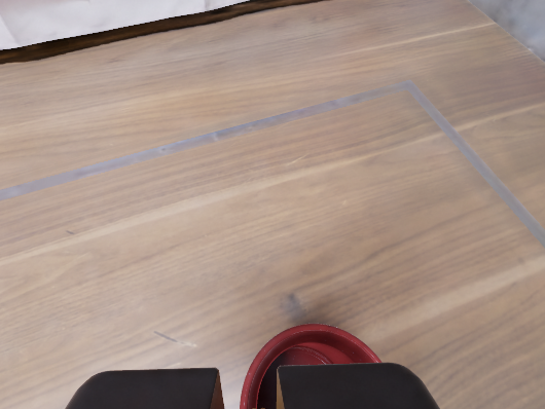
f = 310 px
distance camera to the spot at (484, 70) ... 18 inches
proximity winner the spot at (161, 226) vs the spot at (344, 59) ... the spot at (161, 226)
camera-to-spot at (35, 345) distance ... 9 inches
